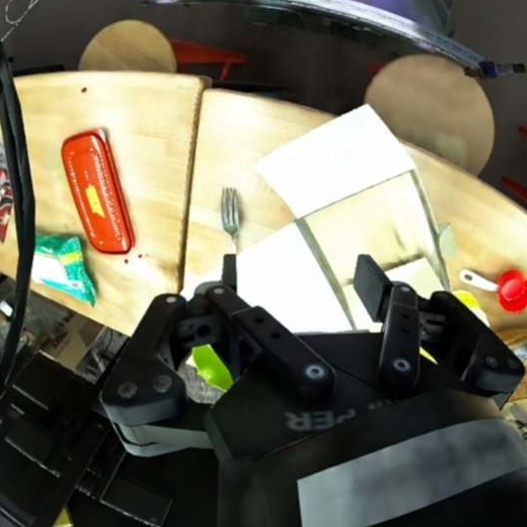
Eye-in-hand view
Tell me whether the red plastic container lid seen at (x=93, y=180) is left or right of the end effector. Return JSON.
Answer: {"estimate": "left"}
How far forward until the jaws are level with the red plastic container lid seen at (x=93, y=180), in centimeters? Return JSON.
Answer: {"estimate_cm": 32.7}
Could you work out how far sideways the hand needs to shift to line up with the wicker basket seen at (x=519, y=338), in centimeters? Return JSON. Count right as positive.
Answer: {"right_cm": 41.2}
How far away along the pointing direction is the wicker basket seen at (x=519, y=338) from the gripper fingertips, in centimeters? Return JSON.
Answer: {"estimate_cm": 9.0}
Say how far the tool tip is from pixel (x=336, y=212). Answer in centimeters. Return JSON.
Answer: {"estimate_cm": 10.2}
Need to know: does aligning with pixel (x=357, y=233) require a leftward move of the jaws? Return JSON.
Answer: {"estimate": false}
